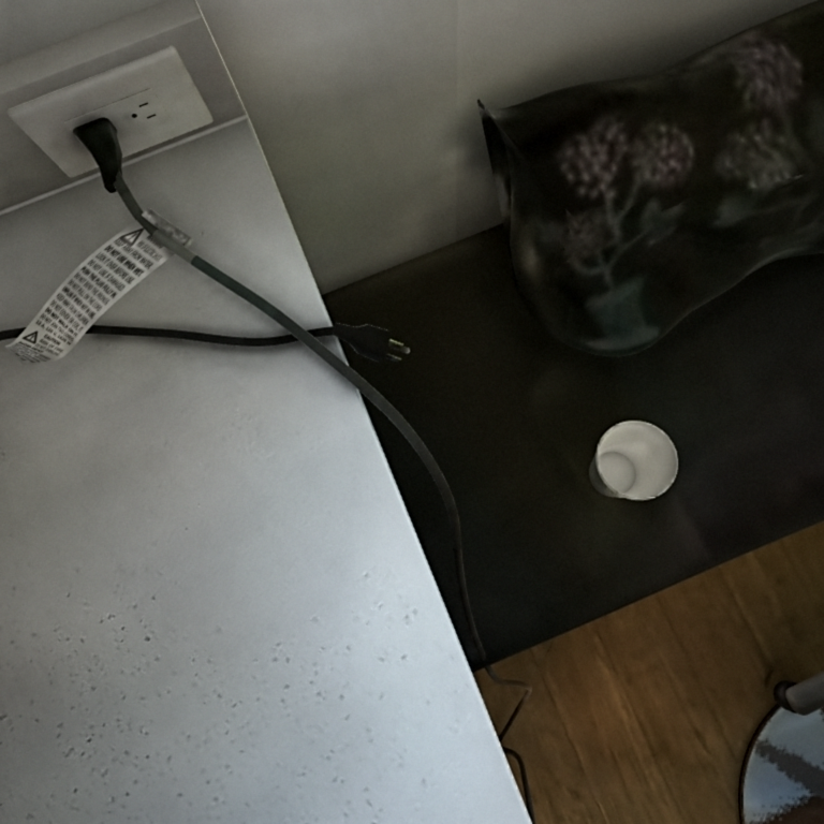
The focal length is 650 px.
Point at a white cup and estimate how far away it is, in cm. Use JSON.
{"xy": [635, 453], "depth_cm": 80.7}
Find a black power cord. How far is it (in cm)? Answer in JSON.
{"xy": [109, 329], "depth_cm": 49.4}
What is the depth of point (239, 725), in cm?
43.2
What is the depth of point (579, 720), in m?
1.260
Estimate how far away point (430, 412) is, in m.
0.868
